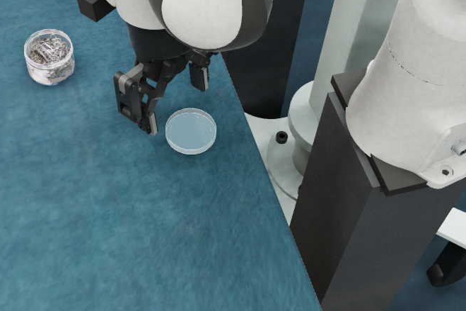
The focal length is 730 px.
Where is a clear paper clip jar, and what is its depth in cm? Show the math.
Pixel: (46, 74)
Opposite edges: (43, 29), (57, 84)
Size in pixels = √((57 - 43)² + (84 - 29)²) = 57 px
True size ≈ 7.0 cm
Depth = focal length × true size / size in pixels = 730 × 7.0 / 57 = 89.6 cm
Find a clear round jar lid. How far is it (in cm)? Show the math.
Pixel: (186, 123)
Opposite edges: (165, 131), (216, 131)
Size in pixels = 216 - 165 = 51 px
True size ≈ 6.0 cm
Depth = focal length × true size / size in pixels = 730 × 6.0 / 51 = 85.9 cm
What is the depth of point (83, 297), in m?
0.749
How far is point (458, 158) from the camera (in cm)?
84.3
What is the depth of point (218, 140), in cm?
86.7
